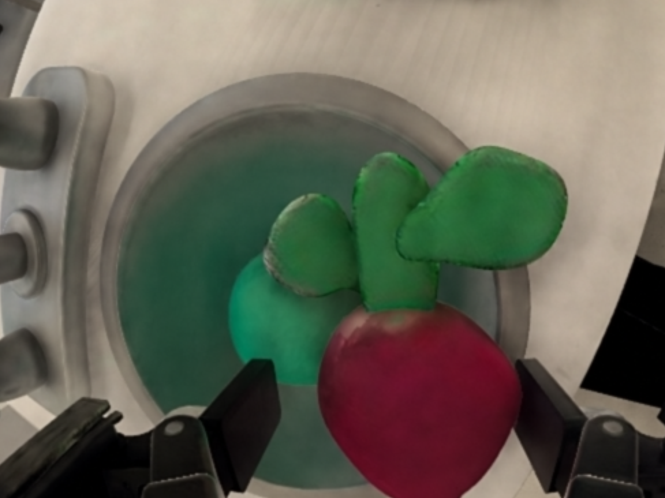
Along the camera's viewing axis, the tap knob at [23, 360] is 0.117 m out.
Between the pink plushy at [455, 394] and the spot at [321, 188], the one more in the foreground is the pink plushy at [455, 394].
Straight-line distance, the pink plushy at [455, 394] to the tap knob at [23, 360]: 0.172 m.
Between the spot at [186, 318] and the spot at [133, 266], the nearer to the camera turns out to be the spot at [133, 266].
From the spot at [538, 355] to the spot at [294, 401] it is 0.117 m.
Measured from the camera, the closer of the spot at [570, 389] and the spot at [294, 401] is the spot at [570, 389].
